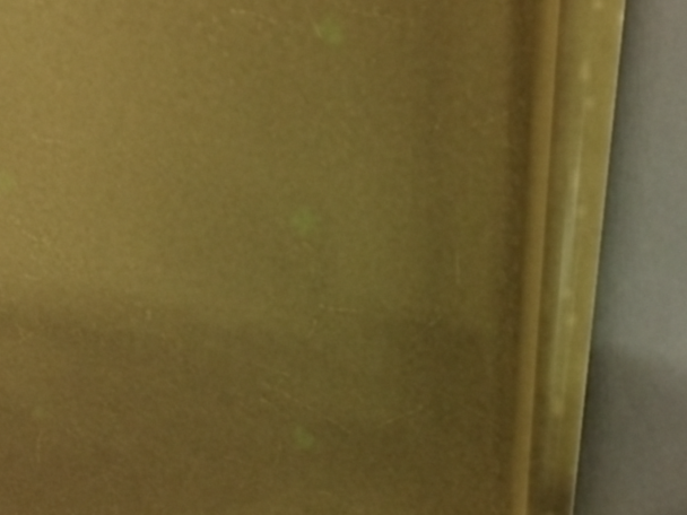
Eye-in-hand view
[request] Quick one: the surface at (x=142, y=448) or the surface at (x=167, y=14), which is farther out from the camera?
[reply] The surface at (x=142, y=448).
[request] What's the depth to the surface at (x=458, y=118)? I need it in m. Round it.
[reply] 0.09 m.
[request] does the surface at (x=52, y=482) exceed 0.3 m in distance from the camera
[reply] No.
[request] Tell me if the surface at (x=537, y=295) is farther away than the surface at (x=293, y=381).
[reply] No.
[request] The surface at (x=356, y=288): less than 0.2 m from camera?
[reply] Yes.
[request] Not the pixel distance, the real one: how far is the surface at (x=356, y=288) from the surface at (x=293, y=381)? I need it in m. Round it.
[reply] 0.02 m.
